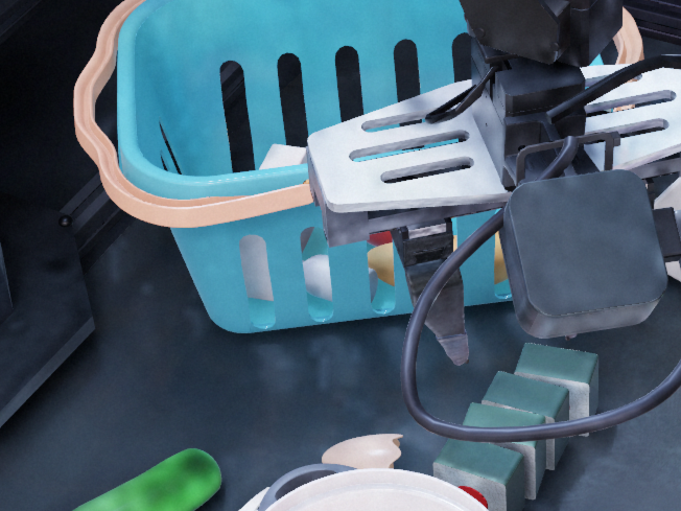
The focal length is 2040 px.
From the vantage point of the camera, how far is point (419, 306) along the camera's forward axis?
0.672m

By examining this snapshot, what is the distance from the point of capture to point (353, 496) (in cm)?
86.9

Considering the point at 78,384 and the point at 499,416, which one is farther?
the point at 78,384

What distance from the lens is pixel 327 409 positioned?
40.36 inches

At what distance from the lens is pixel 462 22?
1114 mm

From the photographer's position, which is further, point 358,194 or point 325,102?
point 325,102

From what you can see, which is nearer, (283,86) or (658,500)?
(658,500)

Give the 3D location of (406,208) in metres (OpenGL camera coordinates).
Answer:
(0.024, 0.017, -0.738)

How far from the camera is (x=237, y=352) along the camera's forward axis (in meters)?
1.061

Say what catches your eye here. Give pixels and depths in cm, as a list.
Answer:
- blue basket [189, 32]: 110.1 cm
- green block [542, 396]: 96.9 cm

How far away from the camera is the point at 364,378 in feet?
3.411

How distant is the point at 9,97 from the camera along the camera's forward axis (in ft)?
4.100

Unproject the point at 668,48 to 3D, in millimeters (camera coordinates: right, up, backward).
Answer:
(199, 126, -1236)

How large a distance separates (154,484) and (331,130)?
0.279m

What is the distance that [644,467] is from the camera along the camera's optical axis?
3.213ft

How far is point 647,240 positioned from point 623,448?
34.6 centimetres

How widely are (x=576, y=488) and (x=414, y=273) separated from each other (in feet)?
0.853

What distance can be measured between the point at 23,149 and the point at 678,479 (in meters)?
0.454
